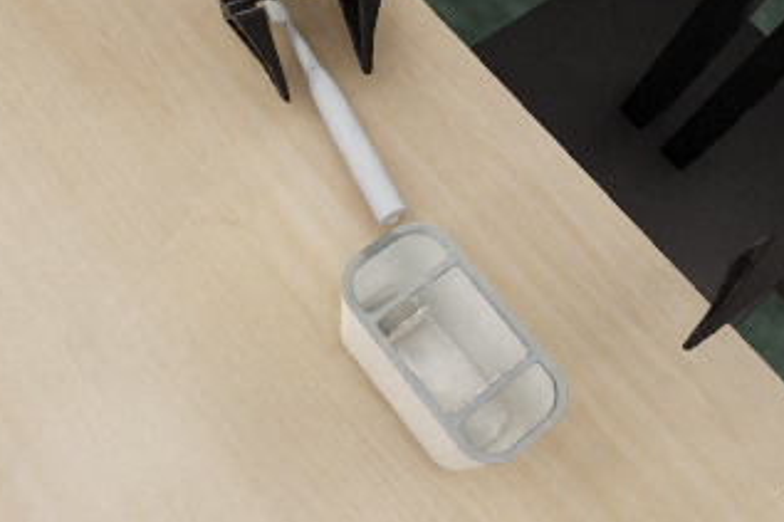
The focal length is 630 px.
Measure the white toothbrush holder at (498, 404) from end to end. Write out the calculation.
Physical span ≈ 15.0 cm
Opposite edges: (361, 251), (526, 450)
Apparent span = sqrt((526 - 361)^2 + (450 - 251)^2) = 259 px
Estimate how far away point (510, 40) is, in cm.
104.4
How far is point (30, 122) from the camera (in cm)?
49.9
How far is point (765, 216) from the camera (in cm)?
100.0
